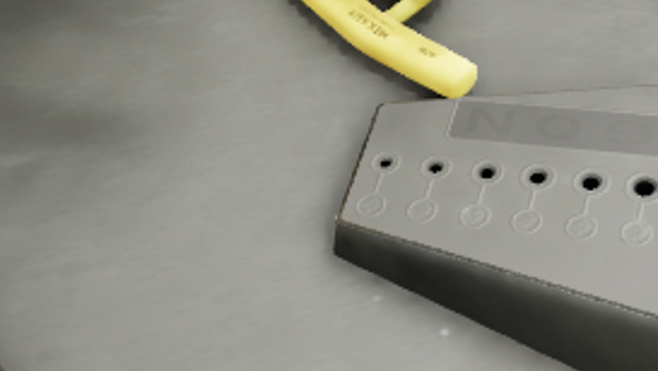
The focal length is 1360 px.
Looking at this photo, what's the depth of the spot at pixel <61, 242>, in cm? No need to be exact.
That's 43cm.

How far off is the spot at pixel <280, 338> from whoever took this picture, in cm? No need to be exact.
Close to 40cm.

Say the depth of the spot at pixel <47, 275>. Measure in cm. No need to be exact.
Roughly 42cm.

